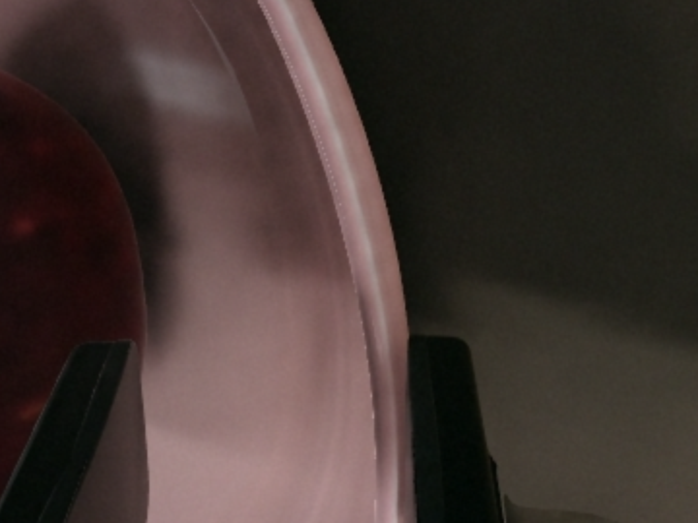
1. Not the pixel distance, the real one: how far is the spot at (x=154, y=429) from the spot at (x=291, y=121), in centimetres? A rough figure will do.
7cm
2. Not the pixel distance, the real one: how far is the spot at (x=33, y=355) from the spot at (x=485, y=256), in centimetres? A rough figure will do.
6cm
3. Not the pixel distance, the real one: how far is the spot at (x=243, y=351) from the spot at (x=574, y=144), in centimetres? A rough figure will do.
6cm
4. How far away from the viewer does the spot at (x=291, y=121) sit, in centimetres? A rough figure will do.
12cm
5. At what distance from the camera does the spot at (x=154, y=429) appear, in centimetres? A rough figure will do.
16cm
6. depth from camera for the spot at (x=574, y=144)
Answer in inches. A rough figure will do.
4in
